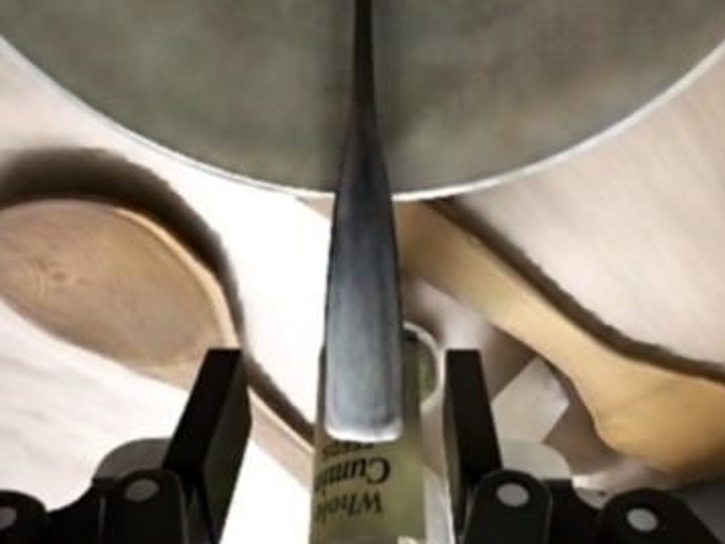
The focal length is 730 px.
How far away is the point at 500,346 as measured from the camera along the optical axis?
276 millimetres

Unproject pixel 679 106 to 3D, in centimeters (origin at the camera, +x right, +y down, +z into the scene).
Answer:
(8.5, -4.4, 19.4)

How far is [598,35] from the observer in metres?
0.140

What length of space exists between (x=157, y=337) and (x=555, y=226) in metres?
0.145

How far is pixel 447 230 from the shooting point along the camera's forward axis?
22.3 centimetres

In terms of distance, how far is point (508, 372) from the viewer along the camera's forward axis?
289 mm

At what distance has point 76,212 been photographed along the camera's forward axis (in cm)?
21.7

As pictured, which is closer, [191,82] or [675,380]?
[191,82]

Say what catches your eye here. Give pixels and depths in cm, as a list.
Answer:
- wooden spoon (51,250): 23.4 cm
- wooden spatula (697,413): 29.9 cm

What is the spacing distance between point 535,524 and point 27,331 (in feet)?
0.761

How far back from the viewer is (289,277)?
0.250 m

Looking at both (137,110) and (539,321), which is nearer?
(137,110)

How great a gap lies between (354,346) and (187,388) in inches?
5.62

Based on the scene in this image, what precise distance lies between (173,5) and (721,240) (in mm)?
178

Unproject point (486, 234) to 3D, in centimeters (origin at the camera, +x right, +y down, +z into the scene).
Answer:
(4.0, -1.2, 23.2)

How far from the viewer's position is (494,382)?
29.5cm

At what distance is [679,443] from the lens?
0.321 metres

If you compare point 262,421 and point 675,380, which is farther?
point 262,421
